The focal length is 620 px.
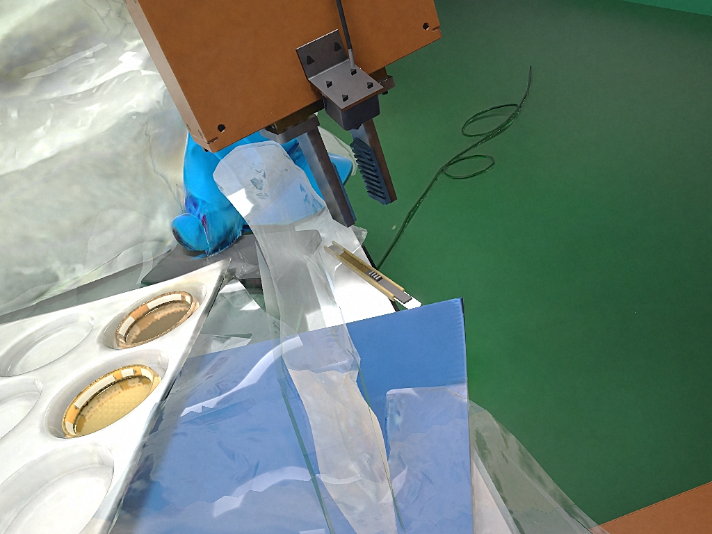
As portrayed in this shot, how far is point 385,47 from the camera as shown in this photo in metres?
0.36

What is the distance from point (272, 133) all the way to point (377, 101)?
0.212 feet

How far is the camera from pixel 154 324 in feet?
1.60

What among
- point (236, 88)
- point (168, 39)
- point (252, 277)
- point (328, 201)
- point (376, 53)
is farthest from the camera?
point (252, 277)

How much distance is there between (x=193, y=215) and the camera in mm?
558

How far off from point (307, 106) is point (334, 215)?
0.08 metres

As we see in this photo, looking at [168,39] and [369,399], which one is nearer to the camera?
[168,39]

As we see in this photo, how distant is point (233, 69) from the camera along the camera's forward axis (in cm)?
32.7

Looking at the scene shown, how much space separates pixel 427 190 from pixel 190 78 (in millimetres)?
1961

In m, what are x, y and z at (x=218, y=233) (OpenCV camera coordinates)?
(-0.120, -0.029, 0.543)

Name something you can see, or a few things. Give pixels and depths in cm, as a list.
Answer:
- thin yellow strip (400, 297): 41.6 cm

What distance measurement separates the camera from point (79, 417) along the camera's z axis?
0.41 meters

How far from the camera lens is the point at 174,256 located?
580 mm

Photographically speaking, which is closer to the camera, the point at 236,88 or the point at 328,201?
the point at 236,88

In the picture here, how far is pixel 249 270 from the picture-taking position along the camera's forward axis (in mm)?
509

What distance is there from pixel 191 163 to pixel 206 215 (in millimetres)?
50

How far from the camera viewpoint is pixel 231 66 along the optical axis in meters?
0.33

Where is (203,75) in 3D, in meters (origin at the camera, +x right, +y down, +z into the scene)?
(-0.078, -0.098, 0.320)
